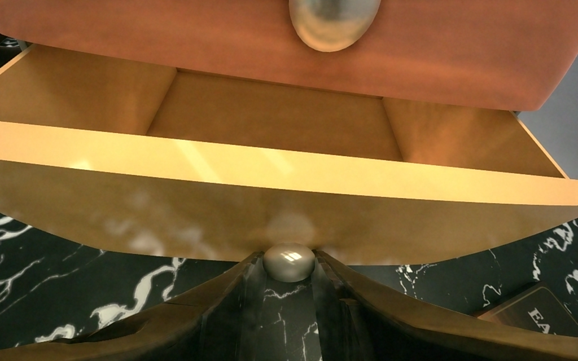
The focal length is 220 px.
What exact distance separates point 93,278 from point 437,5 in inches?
11.23

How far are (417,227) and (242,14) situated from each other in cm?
9.2

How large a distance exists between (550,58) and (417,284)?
0.747 feet

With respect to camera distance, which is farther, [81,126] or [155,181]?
[81,126]

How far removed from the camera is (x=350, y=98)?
0.223 meters

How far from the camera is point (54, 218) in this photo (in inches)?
3.15

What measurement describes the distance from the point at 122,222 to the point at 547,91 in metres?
0.176

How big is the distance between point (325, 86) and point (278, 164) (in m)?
0.041

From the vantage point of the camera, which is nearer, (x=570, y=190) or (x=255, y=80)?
(x=570, y=190)

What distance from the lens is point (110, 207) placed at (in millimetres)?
70

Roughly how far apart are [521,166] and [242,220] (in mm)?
128

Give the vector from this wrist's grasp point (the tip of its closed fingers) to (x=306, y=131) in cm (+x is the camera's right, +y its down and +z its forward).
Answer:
(1.5, -7.3, 8.6)

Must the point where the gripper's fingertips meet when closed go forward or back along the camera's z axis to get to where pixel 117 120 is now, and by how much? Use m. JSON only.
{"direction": "forward", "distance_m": 0.029}

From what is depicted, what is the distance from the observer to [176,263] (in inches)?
8.19

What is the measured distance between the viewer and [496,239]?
0.098m

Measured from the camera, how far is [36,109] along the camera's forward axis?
0.084 m

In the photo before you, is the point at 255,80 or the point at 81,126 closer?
the point at 81,126

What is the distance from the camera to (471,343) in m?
0.019

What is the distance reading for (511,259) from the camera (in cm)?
27.2

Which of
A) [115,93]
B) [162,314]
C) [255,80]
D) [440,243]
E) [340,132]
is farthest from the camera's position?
[255,80]

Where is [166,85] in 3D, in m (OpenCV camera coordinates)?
(-0.106, -0.082, 0.187)

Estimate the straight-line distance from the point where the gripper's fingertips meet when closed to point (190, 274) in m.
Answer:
0.151

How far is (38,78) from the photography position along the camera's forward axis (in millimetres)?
84

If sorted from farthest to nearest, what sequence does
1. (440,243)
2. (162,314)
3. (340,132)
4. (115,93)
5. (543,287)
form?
(543,287)
(340,132)
(115,93)
(440,243)
(162,314)

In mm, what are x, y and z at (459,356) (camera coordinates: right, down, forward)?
(16, 16, 20)

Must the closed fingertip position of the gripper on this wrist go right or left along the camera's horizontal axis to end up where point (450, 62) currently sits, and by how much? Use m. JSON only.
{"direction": "right", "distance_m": 0.056}

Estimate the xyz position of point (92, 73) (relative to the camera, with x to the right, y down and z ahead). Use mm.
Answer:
(-99, -54, 109)
